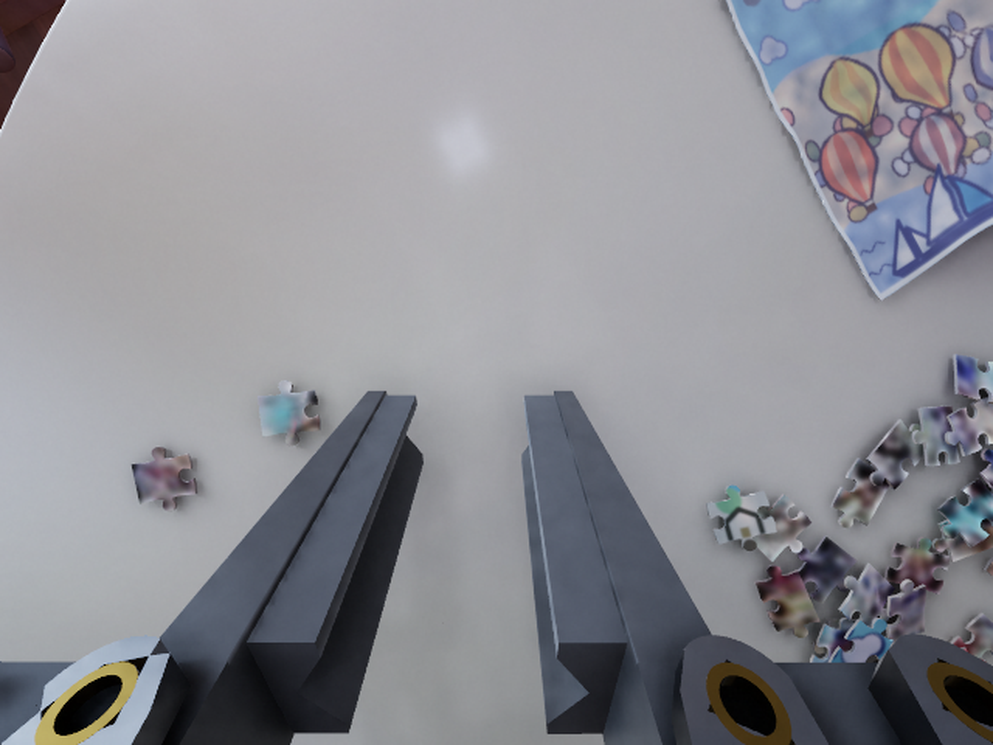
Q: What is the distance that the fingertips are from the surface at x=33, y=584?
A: 6.9 in
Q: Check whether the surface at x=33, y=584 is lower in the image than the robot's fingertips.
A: yes
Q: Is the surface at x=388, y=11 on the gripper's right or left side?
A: left
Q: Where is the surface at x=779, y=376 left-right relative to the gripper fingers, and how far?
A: 4.3 in right
